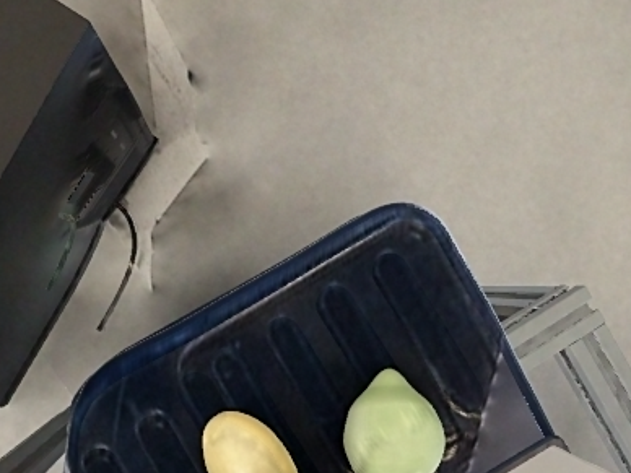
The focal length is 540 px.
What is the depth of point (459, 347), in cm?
21.0
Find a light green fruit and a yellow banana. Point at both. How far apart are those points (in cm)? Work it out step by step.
Light green fruit: pixel (387, 439), depth ≈ 17.8 cm
Yellow banana: pixel (256, 455), depth ≈ 16.1 cm
Gap in the image plane ≈ 4.4 cm
Depth gap = 17.8 - 16.1 = 1.7 cm
Total distance = sqrt(gap in the image plane^2 + depth gap^2) = sqrt(4.4^2 + 1.7^2) = 4.7 cm
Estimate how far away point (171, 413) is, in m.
0.205
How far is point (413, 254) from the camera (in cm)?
20.7
